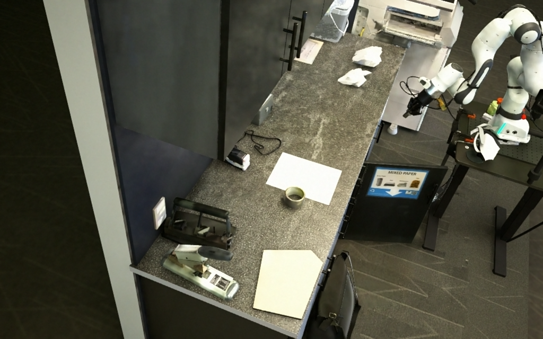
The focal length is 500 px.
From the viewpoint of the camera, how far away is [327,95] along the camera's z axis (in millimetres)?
2657

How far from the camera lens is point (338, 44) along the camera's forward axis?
9.958 feet

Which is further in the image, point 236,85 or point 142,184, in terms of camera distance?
point 142,184

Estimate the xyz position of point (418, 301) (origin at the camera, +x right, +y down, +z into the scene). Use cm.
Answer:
(83.1, 74.4, 281.2)

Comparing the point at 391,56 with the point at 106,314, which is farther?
the point at 391,56

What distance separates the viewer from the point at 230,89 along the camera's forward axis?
116.0cm

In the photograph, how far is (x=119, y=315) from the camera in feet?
7.058

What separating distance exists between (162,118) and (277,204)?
906 millimetres

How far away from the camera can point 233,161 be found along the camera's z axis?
86.09 inches

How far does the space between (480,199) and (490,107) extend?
0.822m

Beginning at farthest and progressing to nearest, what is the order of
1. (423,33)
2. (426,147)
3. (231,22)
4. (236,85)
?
(426,147), (423,33), (236,85), (231,22)

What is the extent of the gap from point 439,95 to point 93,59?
70.49 inches

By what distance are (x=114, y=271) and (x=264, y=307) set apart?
0.603 metres

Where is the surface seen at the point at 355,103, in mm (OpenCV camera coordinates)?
(441, -351, 2630)

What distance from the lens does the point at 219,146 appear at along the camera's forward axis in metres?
1.259

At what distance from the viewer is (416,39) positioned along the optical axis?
3.032m

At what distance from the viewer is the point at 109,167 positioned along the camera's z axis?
4.813ft
